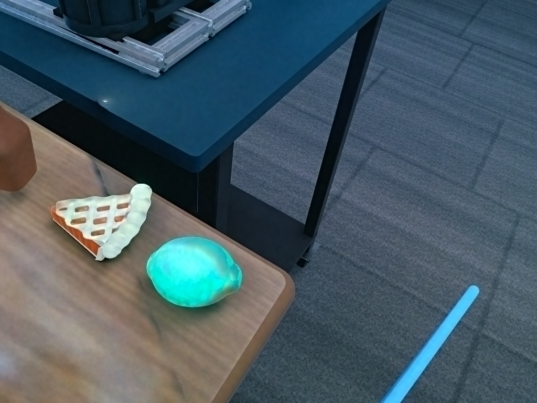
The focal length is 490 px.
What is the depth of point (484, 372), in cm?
115.4
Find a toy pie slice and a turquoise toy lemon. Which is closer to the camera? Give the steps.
Toy pie slice: pixel (94, 215), depth ≈ 34.8 cm
Turquoise toy lemon: pixel (179, 276), depth ≈ 29.7 cm
Comparison: 29.7 < 34.8
Closer to the camera: turquoise toy lemon
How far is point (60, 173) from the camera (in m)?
0.397
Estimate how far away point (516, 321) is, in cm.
126.0
